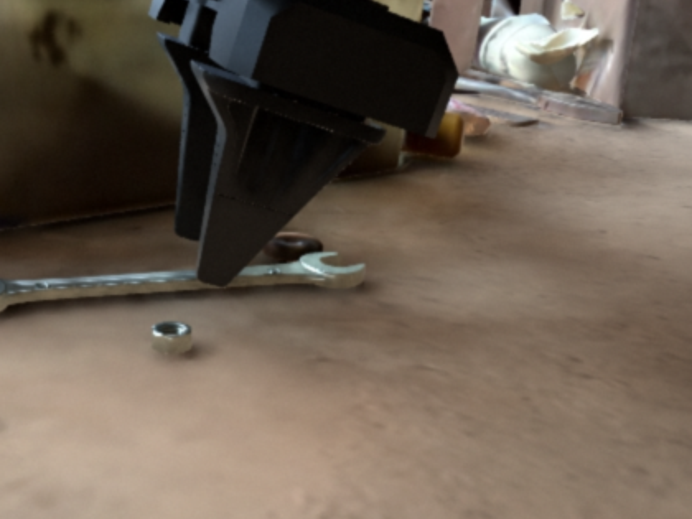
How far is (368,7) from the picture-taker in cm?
25.7

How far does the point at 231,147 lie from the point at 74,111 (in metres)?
0.143

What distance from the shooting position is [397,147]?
56.6 cm

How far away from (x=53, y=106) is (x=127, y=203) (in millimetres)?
59

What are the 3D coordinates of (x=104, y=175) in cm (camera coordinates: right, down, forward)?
(-10.7, -3.8, 43.5)

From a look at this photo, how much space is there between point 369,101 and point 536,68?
0.664m

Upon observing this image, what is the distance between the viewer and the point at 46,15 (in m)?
0.398

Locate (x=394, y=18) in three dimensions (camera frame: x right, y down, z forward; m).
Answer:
(0.013, -0.063, 0.259)

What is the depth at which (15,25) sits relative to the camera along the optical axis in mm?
389

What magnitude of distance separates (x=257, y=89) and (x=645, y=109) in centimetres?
60.5

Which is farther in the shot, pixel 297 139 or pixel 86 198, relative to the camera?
pixel 86 198

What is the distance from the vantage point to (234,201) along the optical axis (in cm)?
31.5

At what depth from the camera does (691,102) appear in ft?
2.696

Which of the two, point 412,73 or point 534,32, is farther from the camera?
point 534,32

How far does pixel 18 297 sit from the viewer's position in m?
0.327

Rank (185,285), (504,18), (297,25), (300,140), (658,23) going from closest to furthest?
(297,25)
(300,140)
(185,285)
(658,23)
(504,18)

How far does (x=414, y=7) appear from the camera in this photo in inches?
21.29
